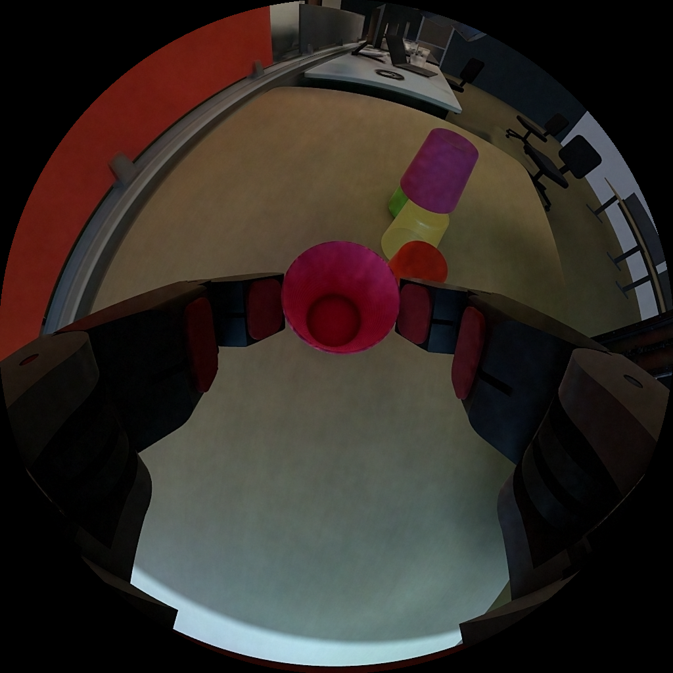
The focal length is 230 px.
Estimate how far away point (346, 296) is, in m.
0.222
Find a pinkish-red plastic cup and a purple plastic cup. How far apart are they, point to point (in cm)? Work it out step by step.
Pinkish-red plastic cup: pixel (365, 302), depth ≈ 20.3 cm
Purple plastic cup: pixel (440, 189), depth ≈ 19.2 cm
Difference in the image plane ≈ 14.9 cm
Depth difference = 20.3 - 19.2 = 1.1 cm
Total distance = √(difference in the image plane² + depth difference²) = √(14.9² + 1.1²) = 14.9 cm
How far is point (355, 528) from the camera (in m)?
0.218
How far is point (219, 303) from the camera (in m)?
0.116
